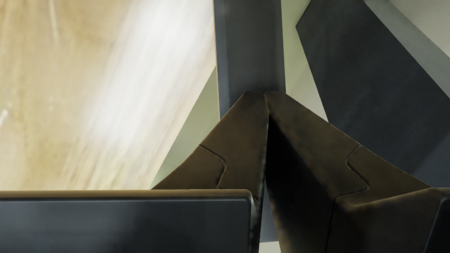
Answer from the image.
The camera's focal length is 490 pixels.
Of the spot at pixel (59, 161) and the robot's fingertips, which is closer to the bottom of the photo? the spot at pixel (59, 161)
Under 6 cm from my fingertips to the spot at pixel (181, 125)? no
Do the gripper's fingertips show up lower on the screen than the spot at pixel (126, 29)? yes
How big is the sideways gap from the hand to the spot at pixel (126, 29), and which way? left: 4.4 cm
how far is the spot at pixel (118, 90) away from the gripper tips about 10.1 cm
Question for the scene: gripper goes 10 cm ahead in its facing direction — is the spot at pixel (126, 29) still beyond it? no
